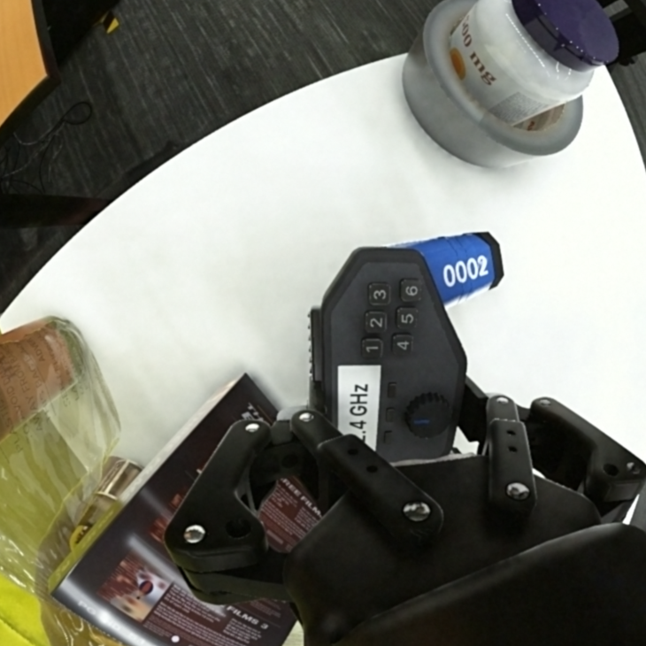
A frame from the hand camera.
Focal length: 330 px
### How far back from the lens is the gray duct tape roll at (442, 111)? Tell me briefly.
About 13.5 cm.

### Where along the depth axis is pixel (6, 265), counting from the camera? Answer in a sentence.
I'd estimate 87.3 cm.

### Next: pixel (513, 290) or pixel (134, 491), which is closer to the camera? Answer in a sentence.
That would be pixel (134, 491).

